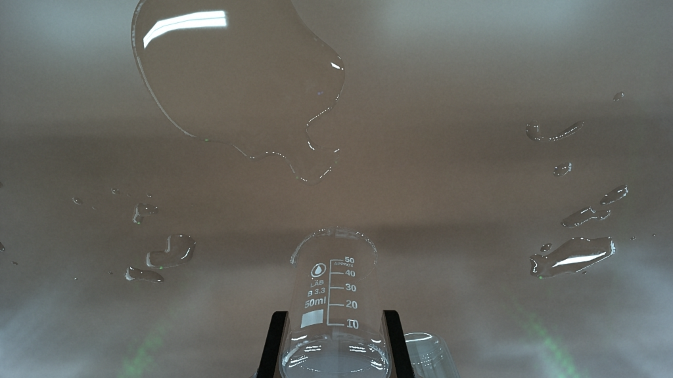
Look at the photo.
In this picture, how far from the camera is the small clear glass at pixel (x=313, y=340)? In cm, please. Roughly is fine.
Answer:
8 centimeters
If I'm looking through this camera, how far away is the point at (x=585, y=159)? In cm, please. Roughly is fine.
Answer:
14 centimeters
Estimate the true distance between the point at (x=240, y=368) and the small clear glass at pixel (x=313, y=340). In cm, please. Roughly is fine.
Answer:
29 centimeters
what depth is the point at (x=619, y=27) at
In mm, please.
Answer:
101 millimeters
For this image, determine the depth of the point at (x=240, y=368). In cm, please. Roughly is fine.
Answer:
28 centimeters
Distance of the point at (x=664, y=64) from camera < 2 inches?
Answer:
nope
